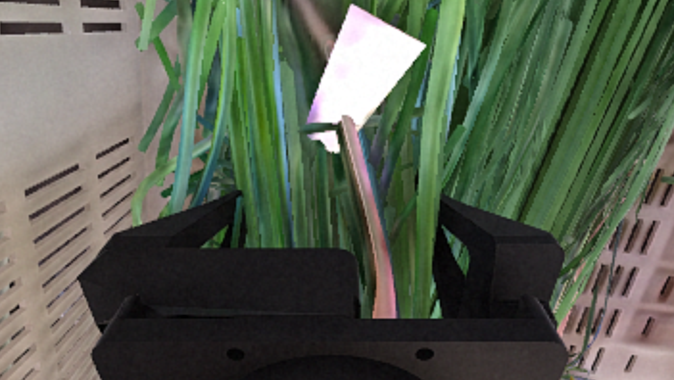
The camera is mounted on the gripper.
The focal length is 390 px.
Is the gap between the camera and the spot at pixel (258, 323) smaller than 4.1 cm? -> No
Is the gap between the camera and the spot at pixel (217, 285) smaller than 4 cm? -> No
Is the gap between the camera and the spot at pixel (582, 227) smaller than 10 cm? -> No
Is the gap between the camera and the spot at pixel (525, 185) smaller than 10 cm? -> No
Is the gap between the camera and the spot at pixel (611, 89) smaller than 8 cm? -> No
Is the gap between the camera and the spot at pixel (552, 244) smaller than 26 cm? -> Yes
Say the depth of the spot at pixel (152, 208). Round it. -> The spot at pixel (152, 208) is at a depth of 26 cm.
